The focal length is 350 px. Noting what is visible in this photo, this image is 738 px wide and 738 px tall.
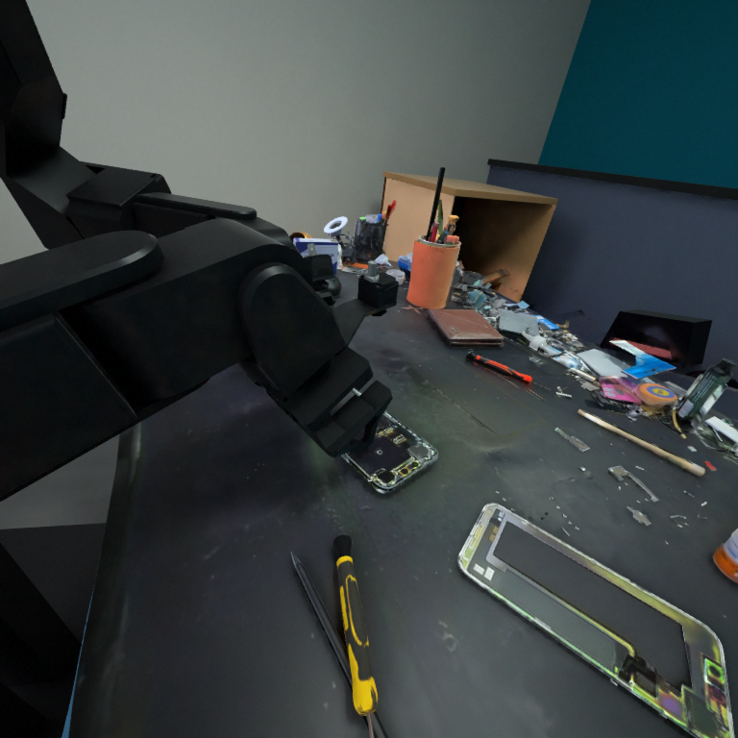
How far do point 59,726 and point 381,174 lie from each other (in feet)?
6.655

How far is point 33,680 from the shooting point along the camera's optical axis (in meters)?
0.542

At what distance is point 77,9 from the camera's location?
1.108 meters

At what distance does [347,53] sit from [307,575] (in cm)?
188.8

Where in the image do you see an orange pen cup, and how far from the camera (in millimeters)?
(435, 257), 631 millimeters

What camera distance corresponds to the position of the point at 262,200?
5.269 feet

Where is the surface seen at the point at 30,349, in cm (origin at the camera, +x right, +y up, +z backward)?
(-12.6, 0.7, -12.9)

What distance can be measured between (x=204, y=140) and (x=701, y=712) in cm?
185.9

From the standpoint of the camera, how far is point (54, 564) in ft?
2.273

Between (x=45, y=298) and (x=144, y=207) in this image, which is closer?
(x=45, y=298)

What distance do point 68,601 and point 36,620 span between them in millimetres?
183

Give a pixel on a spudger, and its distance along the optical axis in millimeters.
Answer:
(314, 598), 223 millimeters

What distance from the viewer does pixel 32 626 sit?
49.0 cm

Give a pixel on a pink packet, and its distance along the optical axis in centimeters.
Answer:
[621, 391], 48.5 centimeters

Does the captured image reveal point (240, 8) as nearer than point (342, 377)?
No

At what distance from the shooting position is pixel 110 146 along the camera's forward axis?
1.308m

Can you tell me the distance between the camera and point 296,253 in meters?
0.190

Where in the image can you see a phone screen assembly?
(651,633)

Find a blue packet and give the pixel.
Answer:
(637, 373)

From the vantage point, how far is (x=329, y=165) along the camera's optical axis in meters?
1.640

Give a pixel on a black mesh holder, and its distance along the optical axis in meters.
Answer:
(369,246), 0.887 meters

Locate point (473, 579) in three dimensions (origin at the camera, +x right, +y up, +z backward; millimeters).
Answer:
(74, -150, -247)

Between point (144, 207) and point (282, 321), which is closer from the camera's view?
point (282, 321)
